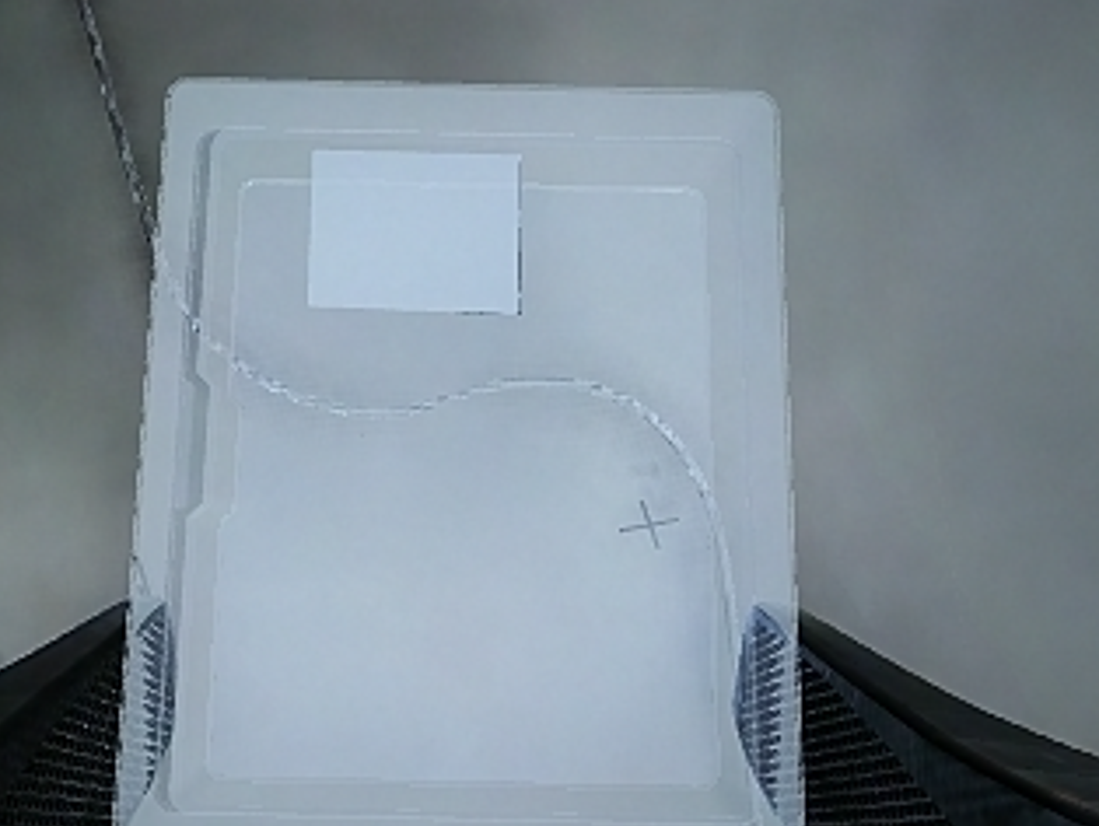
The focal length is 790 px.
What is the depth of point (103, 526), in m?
0.165
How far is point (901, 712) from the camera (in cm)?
8.7
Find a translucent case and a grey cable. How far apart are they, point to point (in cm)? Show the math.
Translucent case: at (579, 383), depth ~ 11.1 cm
Grey cable: at (99, 61), depth ~ 17.4 cm
Gap in the image plane ~ 12.2 cm
Depth gap = 17.4 - 11.1 = 6.3 cm
Total distance = sqrt(gap in the image plane**2 + depth gap**2) = sqrt(12.2**2 + 6.3**2) = 13.7 cm
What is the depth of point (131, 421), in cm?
16.7
